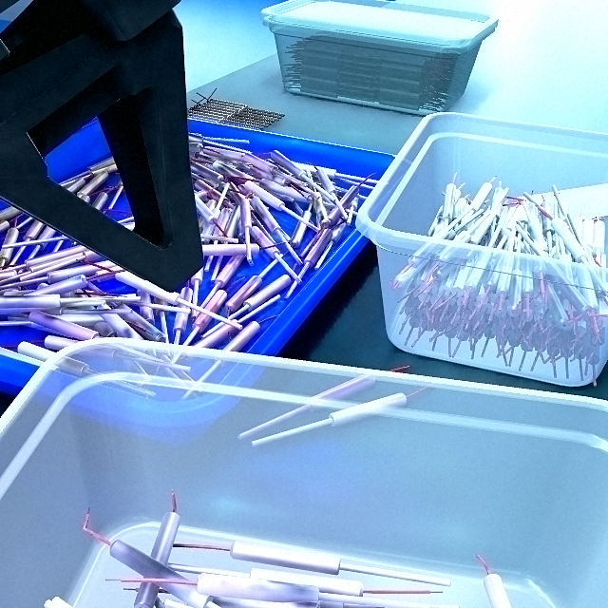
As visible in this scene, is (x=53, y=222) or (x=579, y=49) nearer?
(x=53, y=222)

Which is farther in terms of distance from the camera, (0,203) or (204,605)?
(0,203)

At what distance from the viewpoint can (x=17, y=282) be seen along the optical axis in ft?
1.344

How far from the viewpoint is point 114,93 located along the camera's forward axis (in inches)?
8.42

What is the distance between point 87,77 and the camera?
19.9 cm

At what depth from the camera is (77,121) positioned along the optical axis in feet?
0.691

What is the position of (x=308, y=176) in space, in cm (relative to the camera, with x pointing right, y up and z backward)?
(0.3, 8.2, -52.9)

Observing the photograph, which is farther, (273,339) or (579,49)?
(579,49)

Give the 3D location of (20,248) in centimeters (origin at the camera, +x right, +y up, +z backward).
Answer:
(-15.6, 3.1, -45.3)

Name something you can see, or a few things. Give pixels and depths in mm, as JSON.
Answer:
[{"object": "cylindrical components", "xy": [478, 231], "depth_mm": 427}, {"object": "slim cylinder", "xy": [275, 154], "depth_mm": 539}, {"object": "large clear box", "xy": [362, 78], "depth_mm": 733}]

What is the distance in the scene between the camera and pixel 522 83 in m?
0.850

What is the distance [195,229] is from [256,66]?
0.648 metres

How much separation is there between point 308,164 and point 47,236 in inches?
7.03

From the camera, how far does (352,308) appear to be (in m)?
0.429

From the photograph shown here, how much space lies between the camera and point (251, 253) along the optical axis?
44.7 centimetres

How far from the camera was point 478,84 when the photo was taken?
0.838 meters

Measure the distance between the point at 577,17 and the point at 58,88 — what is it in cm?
115.2

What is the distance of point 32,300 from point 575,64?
758 millimetres
